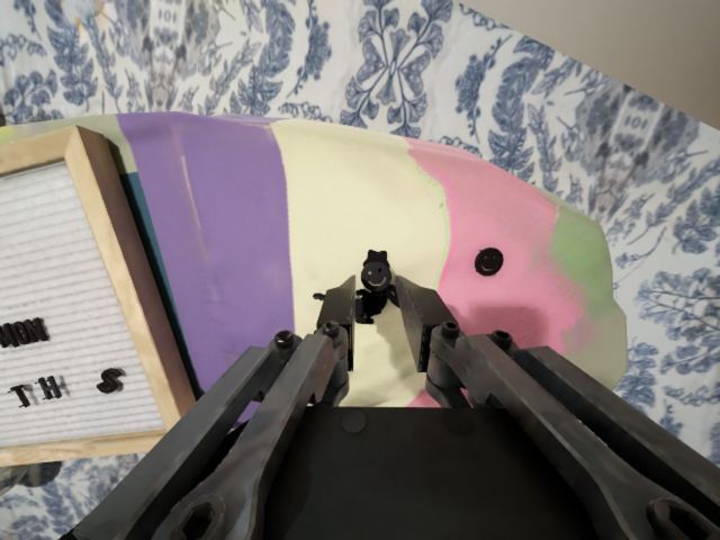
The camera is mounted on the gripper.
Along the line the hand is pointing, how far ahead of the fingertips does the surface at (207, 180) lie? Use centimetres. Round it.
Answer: Approx. 4 cm.
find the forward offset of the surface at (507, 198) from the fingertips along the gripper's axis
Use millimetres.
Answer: Approx. 24 mm.
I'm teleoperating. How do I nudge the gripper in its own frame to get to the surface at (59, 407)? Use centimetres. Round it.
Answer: Left 25 cm / down 11 cm / forward 1 cm.
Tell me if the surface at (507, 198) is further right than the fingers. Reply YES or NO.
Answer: YES.
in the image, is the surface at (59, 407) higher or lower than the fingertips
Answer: Lower.
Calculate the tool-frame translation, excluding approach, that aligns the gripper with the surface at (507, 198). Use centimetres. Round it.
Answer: Right 8 cm / up 4 cm.
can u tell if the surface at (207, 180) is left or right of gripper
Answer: Left.
